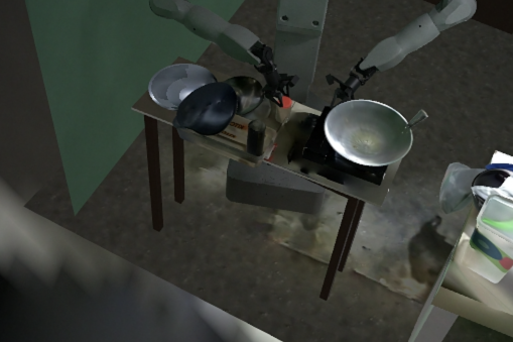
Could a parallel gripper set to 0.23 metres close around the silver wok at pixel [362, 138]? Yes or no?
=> No
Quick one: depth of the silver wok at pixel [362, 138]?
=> In this image, the depth of the silver wok at pixel [362, 138] is roughly 2.74 metres.
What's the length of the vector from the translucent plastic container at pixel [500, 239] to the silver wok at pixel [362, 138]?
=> Taking depth into account, the translucent plastic container at pixel [500, 239] and the silver wok at pixel [362, 138] are 0.69 metres apart.
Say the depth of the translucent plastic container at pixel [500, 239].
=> The z-distance from the camera to the translucent plastic container at pixel [500, 239] is 2.30 metres.
